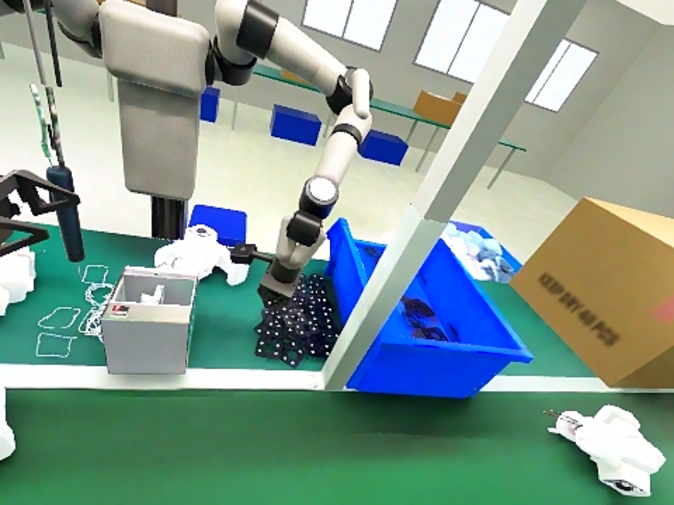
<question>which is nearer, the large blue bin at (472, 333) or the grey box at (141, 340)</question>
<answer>the grey box</answer>
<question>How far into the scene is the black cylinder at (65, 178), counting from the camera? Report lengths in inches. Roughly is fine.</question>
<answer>Estimated at 19 inches.</answer>
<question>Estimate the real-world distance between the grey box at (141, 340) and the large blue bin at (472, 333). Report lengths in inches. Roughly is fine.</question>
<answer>Just about 28 inches.</answer>
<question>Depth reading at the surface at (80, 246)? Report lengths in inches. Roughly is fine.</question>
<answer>Roughly 22 inches from the viewpoint.</answer>
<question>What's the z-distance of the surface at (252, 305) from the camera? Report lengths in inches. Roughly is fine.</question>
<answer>Roughly 29 inches from the viewpoint.</answer>
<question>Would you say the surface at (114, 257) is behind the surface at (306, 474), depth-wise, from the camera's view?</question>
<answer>yes</answer>
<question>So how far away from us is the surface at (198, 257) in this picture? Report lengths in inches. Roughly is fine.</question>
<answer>I'd say 27 inches.</answer>
